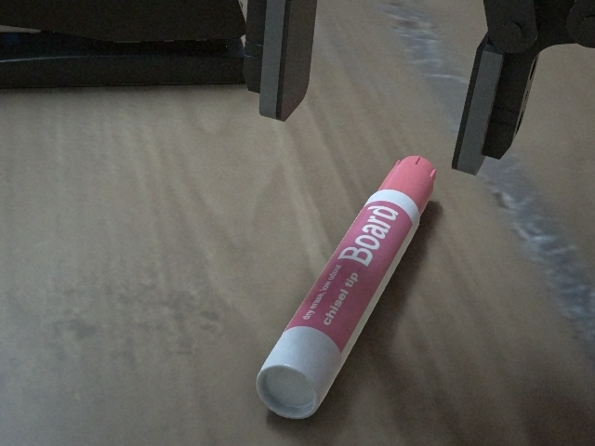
Q1. what is distance of pixel <155, 342> to the camera
a. 523 mm b. 333 mm
A1. b

Q2. Between the pink marker located at <324, 327> and pixel <155, 342>, how far is it?
a. 230 mm b. 51 mm c. 24 mm d. 108 mm
A2. b

Q3. How do pixel <28, 6> and the pink marker located at <324, 327> compare, which is closer to the camera?
a. pixel <28, 6> b. the pink marker located at <324, 327>
A3. b

